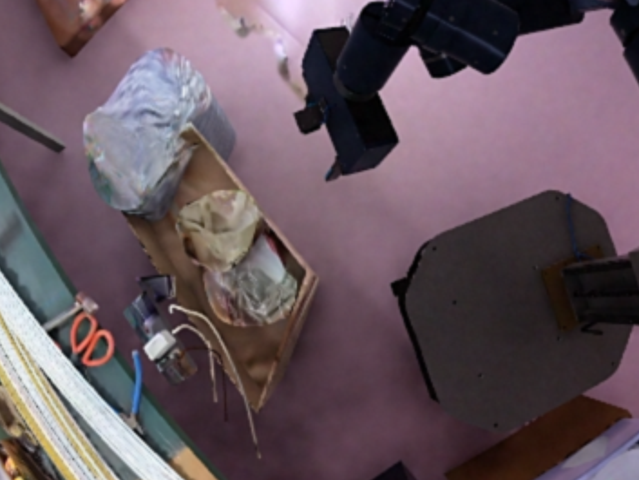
Seen from the camera, of the point at 129,115 and the red handled scissors at 76,350 the further one is the point at 129,115.
Of the point at 551,339 and the point at 399,98, the shallower in depth is the point at 551,339.
The estimated depth of the point at 371,290 from the camera is 149.2cm.
The real-world distance between the point at 551,339 and the red handled scissors at 76,350 is approximately 106.0cm.
The estimated distance from the point at 129,115 to the point at 391,49 is 91.4cm.
Measured in 3D, the distance from the point at 371,290 to the point at 332,80 is 106.5cm.
